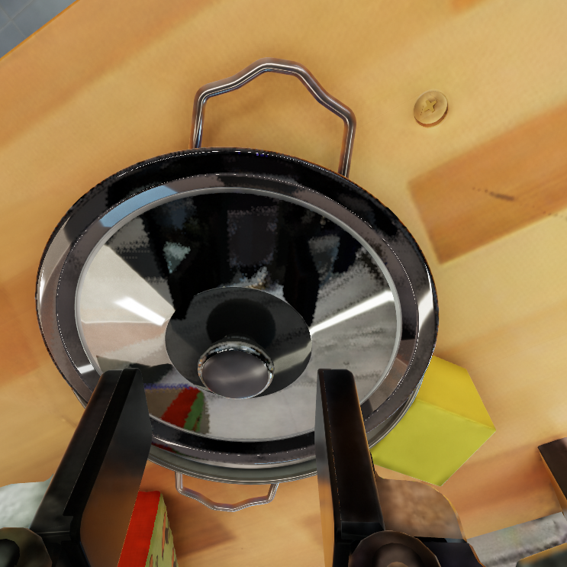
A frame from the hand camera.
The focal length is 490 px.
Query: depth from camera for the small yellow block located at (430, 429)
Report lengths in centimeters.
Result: It's about 14.3 cm away.
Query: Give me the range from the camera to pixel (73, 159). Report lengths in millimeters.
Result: That's 137 mm.
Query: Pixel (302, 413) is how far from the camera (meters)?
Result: 0.138 m or so.
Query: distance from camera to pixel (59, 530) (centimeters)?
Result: The camera is 6.7 cm from pixel (59, 530).
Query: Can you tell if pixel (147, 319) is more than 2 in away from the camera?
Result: yes
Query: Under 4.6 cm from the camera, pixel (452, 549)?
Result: no
